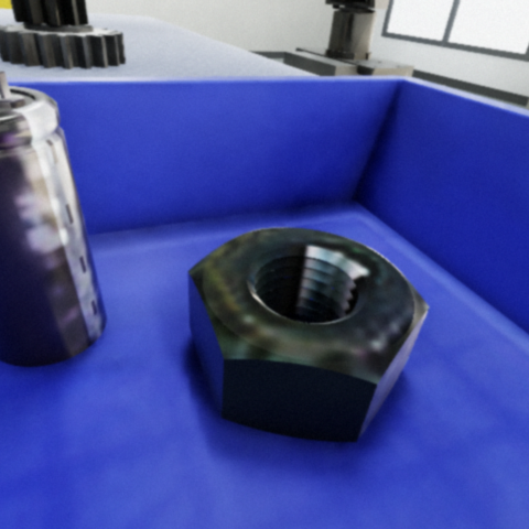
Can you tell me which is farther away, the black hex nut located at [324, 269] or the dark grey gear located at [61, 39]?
the dark grey gear
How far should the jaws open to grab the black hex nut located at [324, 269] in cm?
4.5cm
